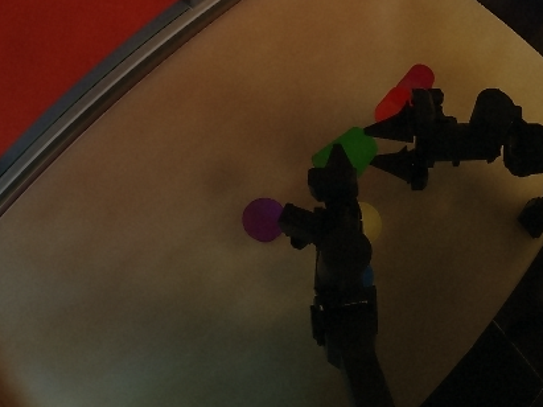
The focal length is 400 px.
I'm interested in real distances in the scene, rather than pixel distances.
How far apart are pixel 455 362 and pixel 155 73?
89.2 cm

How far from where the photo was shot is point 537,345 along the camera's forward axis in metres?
1.385

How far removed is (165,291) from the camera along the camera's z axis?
2.431 ft

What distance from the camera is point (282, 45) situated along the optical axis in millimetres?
883

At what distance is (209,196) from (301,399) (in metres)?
0.432

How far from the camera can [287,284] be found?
745 mm

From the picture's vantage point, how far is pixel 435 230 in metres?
0.771

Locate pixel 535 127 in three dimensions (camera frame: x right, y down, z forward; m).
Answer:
(0.397, -0.113, 0.510)

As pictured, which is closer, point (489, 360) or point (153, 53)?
point (153, 53)

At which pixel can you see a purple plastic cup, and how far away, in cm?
[264,227], 77.2 cm

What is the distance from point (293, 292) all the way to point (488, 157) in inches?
16.37

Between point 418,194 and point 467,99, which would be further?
point 467,99

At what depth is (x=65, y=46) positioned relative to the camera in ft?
2.234

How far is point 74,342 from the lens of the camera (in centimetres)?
71.1

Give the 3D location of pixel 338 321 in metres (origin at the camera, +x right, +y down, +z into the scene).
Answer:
(0.083, 0.141, 0.469)

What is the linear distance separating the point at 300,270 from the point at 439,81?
541 mm

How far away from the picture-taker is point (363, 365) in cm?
41.4

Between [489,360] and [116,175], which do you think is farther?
[489,360]
